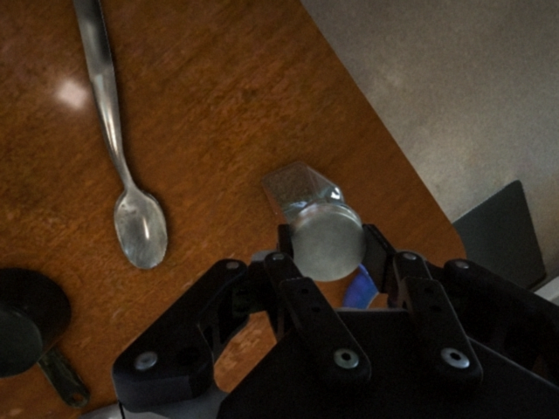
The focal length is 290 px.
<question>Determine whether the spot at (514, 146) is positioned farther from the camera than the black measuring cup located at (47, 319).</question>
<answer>yes</answer>
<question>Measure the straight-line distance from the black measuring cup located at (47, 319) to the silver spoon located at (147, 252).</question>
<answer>Just about 91 millimeters.</answer>
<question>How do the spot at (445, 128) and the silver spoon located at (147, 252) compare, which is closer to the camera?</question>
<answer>The silver spoon located at (147, 252) is in front.</answer>
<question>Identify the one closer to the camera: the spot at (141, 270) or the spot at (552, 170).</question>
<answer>Going with the spot at (141, 270).</answer>
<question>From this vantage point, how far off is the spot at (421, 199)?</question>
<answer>Depth: 312 millimeters.</answer>
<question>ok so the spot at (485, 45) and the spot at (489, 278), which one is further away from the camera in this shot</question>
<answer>The spot at (485, 45) is further away.</answer>
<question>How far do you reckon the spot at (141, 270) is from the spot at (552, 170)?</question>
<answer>About 1764 millimeters.</answer>
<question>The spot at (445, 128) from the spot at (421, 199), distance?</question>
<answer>I'd say 1028 millimeters.</answer>
